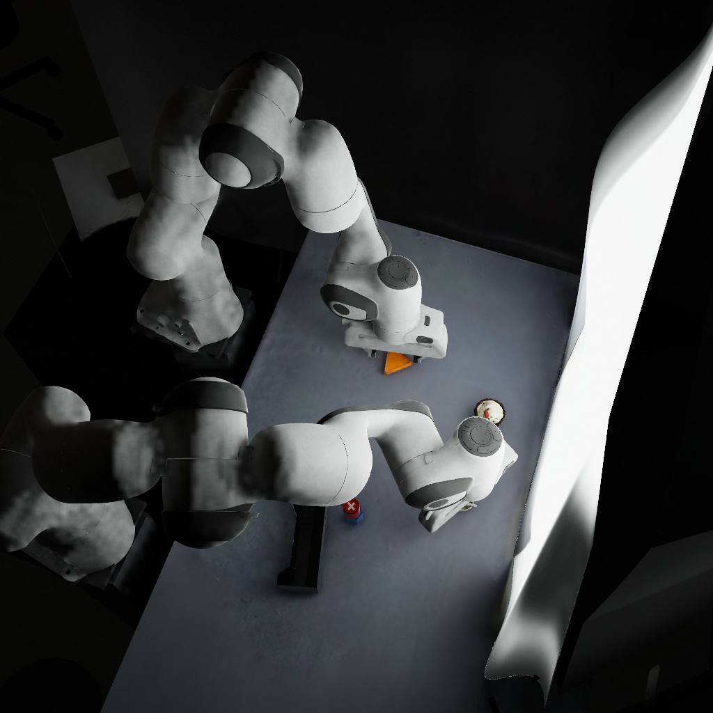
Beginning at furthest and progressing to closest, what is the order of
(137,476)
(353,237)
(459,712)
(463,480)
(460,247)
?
(460,247), (353,237), (459,712), (463,480), (137,476)

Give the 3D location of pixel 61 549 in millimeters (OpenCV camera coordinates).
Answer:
(-503, 329, 1411)

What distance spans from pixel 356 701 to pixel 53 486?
636 millimetres

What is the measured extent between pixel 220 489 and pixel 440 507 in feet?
1.393

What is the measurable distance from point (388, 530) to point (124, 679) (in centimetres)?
52.0

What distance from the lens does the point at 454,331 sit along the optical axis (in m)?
1.723

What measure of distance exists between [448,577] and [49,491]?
714mm

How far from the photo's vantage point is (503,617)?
143.7 cm

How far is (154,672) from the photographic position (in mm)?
1405

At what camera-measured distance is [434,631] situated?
142.8 cm

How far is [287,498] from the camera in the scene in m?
1.056

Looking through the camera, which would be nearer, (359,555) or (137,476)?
(137,476)

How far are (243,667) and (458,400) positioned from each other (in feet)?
2.092

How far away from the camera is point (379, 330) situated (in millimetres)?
1524

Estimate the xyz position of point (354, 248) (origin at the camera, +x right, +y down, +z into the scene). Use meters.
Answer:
(-0.003, -0.192, 1.476)

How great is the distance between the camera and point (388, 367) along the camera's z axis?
5.475 feet

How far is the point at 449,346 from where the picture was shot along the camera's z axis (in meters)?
1.706

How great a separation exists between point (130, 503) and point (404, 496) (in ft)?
1.830

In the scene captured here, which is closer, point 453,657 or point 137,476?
point 137,476

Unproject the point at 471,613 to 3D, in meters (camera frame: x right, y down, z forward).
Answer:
(0.200, 0.447, 1.442)

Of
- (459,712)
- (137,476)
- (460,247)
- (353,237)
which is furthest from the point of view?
(460,247)

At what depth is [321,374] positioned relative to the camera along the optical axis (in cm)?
168.1

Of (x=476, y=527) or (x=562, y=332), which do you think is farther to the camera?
(x=562, y=332)
